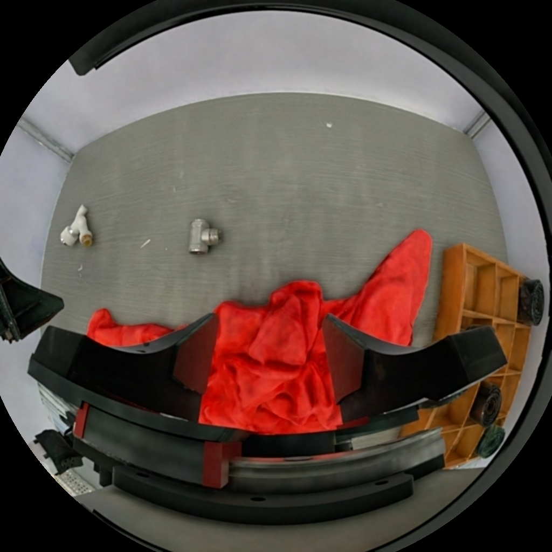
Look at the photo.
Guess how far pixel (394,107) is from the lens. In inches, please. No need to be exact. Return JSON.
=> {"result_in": 11}
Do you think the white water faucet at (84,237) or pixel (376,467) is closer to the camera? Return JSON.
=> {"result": "pixel (376,467)"}
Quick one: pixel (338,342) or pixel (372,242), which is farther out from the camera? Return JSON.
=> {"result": "pixel (372,242)"}
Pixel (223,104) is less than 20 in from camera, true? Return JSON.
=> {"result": true}
